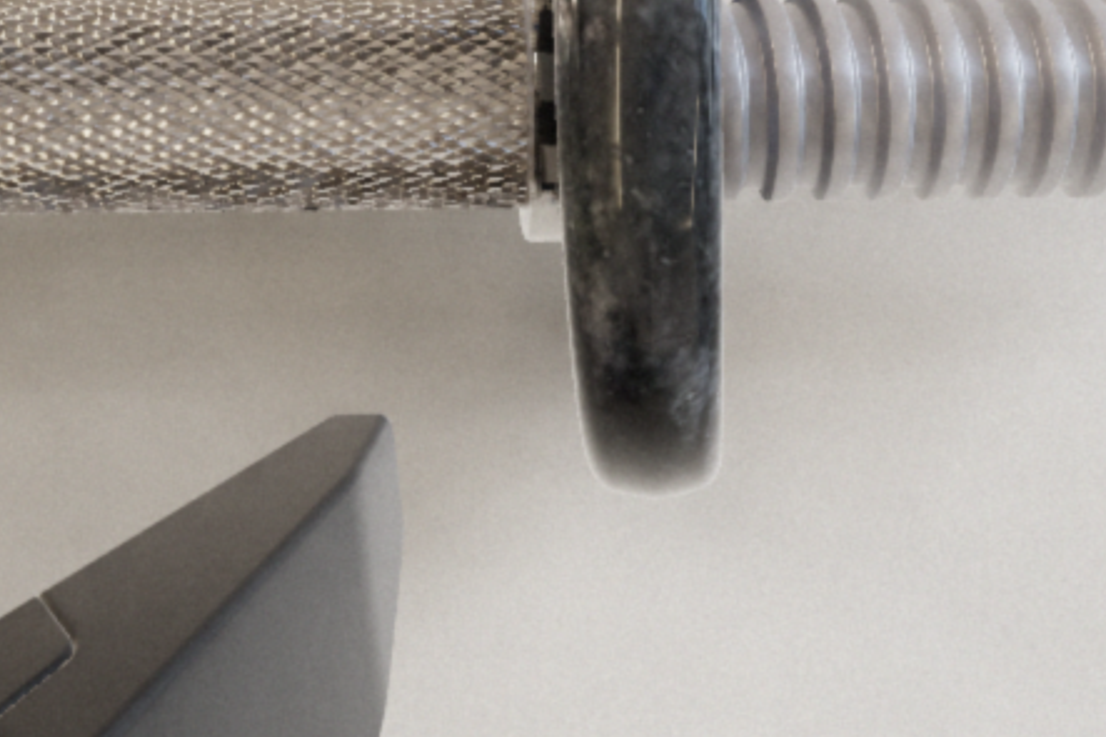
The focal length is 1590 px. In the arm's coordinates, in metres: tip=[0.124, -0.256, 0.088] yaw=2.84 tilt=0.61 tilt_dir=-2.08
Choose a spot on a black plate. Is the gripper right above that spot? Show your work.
Black plate: pixel (667, 375)
Spot straight below the gripper: (595, 554)
Offset right in the image ≈ -0.001 m
Offset up in the image ≈ 0.014 m
Image right, in the arm's axes = (cos(yaw), sin(yaw)) = (cos(2.84), sin(2.84)) = (-0.955, 0.297)
Image up, in the arm's axes = (-sin(yaw), cos(yaw)) = (-0.297, -0.955)
Move = offset right · image right + offset up · image up = -0.001 · (-0.955, 0.297) + 0.014 · (-0.297, -0.955) = (-0.003, -0.014) m
Goal = tip + move = (0.124, -0.256) + (-0.003, -0.014) = (0.121, -0.270) m
Distance to move = √((-0.003)² + (-0.014)²) = 0.014 m
Lined up (within 0.02 m)? 0.014 < 0.02, so yes
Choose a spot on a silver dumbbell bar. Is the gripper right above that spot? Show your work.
Silver dumbbell bar: pixel (225, 108)
Spot straight below the gripper: (595, 554)
Offset right in the image ≈ -0.046 m
Offset up in the image ≈ 0.046 m
Image right, in the arm's axes = (cos(yaw), sin(yaw)) = (cos(2.84), sin(2.84)) = (-0.955, 0.297)
Image up, in the arm's axes = (-sin(yaw), cos(yaw)) = (-0.297, -0.955)
Move = offset right · image right + offset up · image up = -0.046 · (-0.955, 0.297) + 0.046 · (-0.297, -0.955) = (0.030, -0.058) m
Goal = tip + move = (0.124, -0.256) + (0.030, -0.058) = (0.154, -0.314) m
Distance to move = √(0.030² + (-0.058)²) = 0.065 m
Lined up (within 0.02 m)? 0.065 ≥ 0.02, so no
